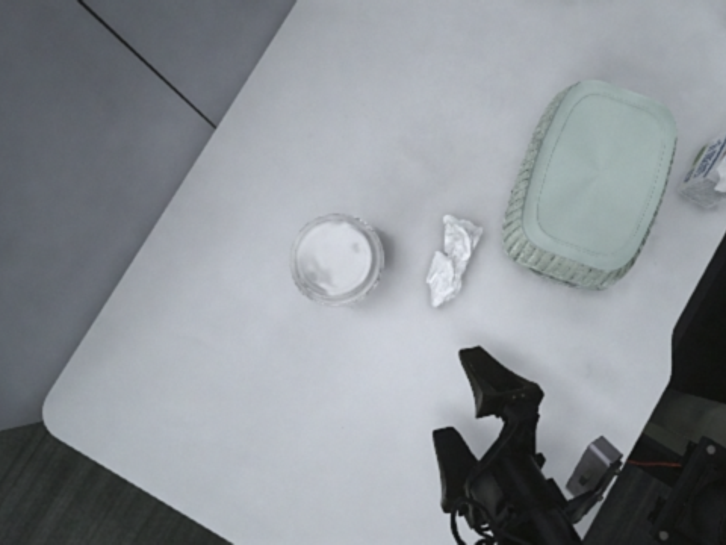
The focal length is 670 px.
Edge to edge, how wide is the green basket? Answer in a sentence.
The span of the green basket from edge to edge is 15.1 cm.
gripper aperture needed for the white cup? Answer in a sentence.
The span of the white cup from edge to edge is 9.2 cm.
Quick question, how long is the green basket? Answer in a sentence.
The maximum extent of the green basket is roughly 21.4 cm.
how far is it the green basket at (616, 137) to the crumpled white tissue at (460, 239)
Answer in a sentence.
The 3D distance between the green basket at (616, 137) and the crumpled white tissue at (460, 239) comes to 20.0 cm.
